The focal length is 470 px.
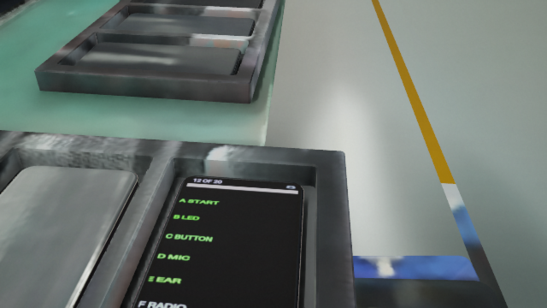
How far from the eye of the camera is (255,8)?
2.043 ft

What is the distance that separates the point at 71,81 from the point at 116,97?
4.4 centimetres

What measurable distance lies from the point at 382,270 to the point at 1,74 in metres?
0.756

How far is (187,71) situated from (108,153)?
0.185m

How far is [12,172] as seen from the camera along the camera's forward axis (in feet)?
0.955

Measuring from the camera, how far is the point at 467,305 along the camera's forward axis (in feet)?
1.689

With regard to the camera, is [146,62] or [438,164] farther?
[438,164]

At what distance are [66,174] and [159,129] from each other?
0.389 feet

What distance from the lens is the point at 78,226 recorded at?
0.245 m

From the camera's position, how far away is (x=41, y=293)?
209 millimetres

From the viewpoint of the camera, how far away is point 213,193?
0.882 ft

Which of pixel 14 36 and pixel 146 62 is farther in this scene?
pixel 14 36

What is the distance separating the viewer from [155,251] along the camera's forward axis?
231 millimetres

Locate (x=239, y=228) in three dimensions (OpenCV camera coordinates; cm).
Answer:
(-1.8, 3.9, 24.6)

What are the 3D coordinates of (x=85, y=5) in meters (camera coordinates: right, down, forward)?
(-0.268, -0.211, 0.663)

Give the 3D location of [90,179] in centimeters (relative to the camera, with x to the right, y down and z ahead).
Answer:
(-10.9, 1.5, 27.8)

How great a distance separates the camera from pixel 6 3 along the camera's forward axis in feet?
2.073

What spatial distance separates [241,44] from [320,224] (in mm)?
318

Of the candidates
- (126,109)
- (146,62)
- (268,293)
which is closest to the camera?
(268,293)

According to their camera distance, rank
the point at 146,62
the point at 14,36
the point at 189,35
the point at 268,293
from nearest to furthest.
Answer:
the point at 268,293 < the point at 146,62 < the point at 189,35 < the point at 14,36

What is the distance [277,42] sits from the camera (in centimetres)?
56.1

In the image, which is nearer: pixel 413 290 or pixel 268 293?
pixel 268 293

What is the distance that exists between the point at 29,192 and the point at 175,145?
8.7 cm
